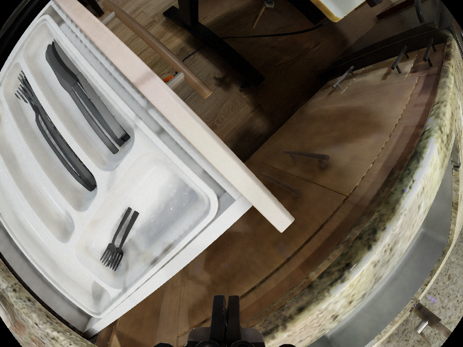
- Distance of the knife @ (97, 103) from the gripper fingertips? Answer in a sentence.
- The distance from the fingertips to the knife @ (97, 103) is 237 mm.
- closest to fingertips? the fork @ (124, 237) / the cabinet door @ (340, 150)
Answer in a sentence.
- From the fingertips, the nearer of the fork @ (124, 237) and the cabinet door @ (340, 150) is the fork.
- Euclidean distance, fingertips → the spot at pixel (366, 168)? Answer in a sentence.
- The gap from the gripper tips to the spot at pixel (366, 168) is around 293 mm.
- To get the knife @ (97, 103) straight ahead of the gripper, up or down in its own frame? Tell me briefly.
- You'd move up.
